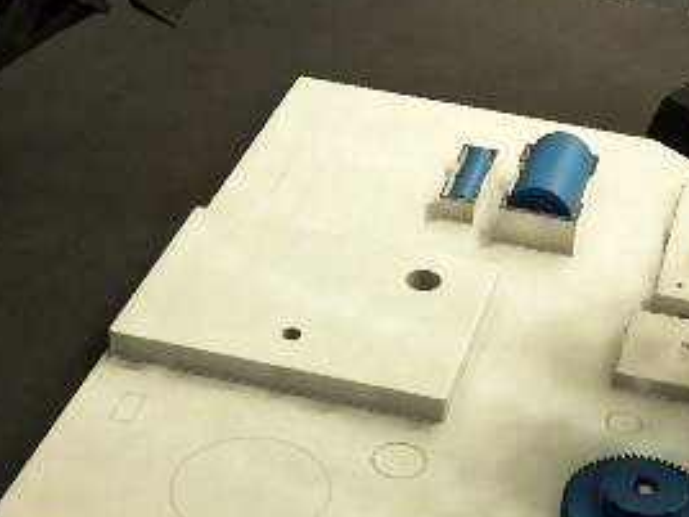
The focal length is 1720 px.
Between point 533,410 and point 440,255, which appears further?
point 440,255

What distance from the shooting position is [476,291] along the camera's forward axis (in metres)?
0.779

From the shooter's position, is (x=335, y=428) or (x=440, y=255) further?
(x=440, y=255)

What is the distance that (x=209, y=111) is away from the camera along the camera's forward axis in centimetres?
94.9

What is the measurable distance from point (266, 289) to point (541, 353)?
4.98 inches

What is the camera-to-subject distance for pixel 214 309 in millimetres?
761

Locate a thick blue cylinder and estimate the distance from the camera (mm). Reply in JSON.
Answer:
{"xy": [554, 189], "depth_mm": 821}

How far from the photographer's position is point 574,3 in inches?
42.49

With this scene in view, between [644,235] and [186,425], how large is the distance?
0.263 meters

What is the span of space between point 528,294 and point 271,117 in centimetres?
21.4

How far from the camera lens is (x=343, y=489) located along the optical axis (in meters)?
0.686

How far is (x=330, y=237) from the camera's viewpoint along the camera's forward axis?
0.811 meters

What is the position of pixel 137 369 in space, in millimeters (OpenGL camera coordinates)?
(-88, -47, -747)

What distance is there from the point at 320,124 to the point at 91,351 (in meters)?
0.218

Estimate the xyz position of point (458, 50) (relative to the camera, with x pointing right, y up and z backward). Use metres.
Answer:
(0.068, 0.124, -1.020)

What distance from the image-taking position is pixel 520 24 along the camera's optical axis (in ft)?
3.451

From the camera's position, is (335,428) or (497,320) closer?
(335,428)

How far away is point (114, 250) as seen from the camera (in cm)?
83.5
